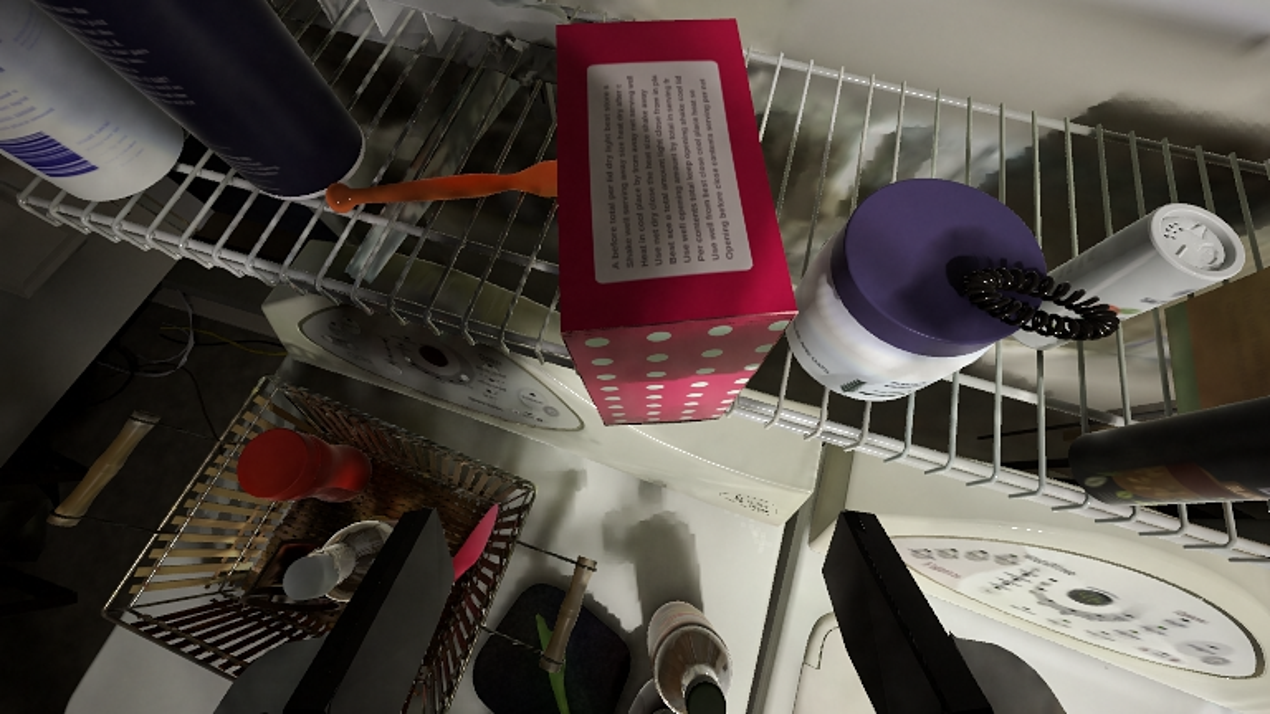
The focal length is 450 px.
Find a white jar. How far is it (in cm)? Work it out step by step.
Position in the image: (864, 372)
Edges: (799, 282), (932, 383)
Apparent size = sqrt((932 - 799)^2 + (383 - 282)^2) = 167 px
Physical size ≈ 8.4 cm
Distance = focal length * physical size / apparent size = 450 * 8.4 / 167 = 22.6 cm
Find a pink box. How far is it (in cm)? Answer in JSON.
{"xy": [667, 270], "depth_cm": 12.7}
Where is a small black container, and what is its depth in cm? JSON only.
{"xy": [1234, 440], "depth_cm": 18.5}
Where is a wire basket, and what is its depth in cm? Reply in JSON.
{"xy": [553, 663], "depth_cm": 38.5}
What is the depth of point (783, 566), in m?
0.58
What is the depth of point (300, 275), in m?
0.29
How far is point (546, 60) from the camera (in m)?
0.36
